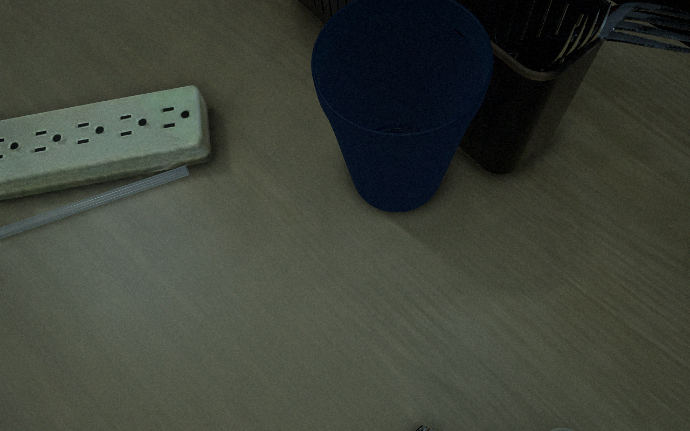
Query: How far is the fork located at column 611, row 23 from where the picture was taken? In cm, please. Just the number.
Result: 26.1
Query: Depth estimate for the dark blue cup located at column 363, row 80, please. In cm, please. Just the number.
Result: 33.1
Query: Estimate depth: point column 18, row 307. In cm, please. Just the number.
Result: 35.9
